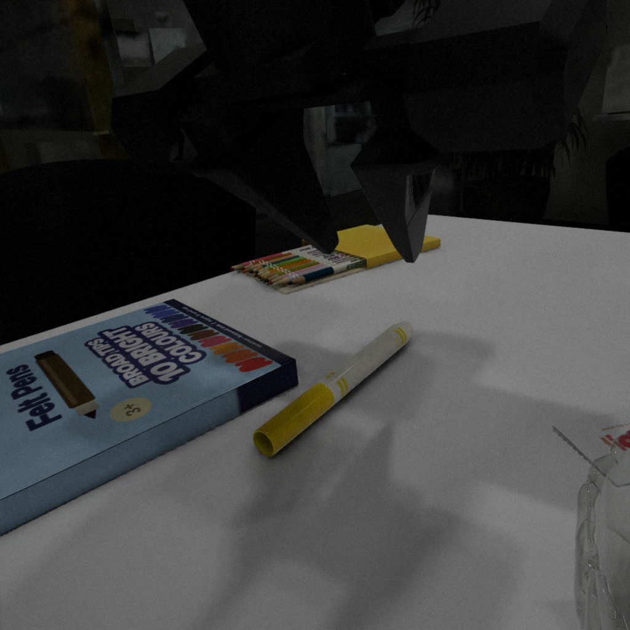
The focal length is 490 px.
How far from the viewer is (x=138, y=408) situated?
0.24 metres

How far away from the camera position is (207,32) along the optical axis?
154mm

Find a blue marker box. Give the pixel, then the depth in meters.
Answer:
[148,379], 0.265 meters

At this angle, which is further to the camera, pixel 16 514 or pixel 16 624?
pixel 16 514

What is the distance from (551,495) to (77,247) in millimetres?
841

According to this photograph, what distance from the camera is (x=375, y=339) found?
0.29 metres

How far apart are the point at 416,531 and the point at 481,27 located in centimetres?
15.9

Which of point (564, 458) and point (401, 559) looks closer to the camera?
point (401, 559)

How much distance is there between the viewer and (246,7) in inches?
5.56

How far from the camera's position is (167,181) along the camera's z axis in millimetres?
852

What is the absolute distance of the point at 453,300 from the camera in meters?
0.37

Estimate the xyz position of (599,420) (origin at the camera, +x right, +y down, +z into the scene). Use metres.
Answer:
(0.128, 0.047, 0.220)

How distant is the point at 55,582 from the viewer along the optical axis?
17.0 cm

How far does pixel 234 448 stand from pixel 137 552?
2.48 inches

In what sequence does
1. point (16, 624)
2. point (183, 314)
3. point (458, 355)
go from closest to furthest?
point (16, 624) < point (458, 355) < point (183, 314)

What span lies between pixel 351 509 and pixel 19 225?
82.0 centimetres

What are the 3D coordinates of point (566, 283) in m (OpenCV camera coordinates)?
(0.197, -0.024, 0.381)

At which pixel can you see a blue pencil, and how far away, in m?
(352,264), 0.465 m

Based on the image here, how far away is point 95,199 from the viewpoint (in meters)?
0.83
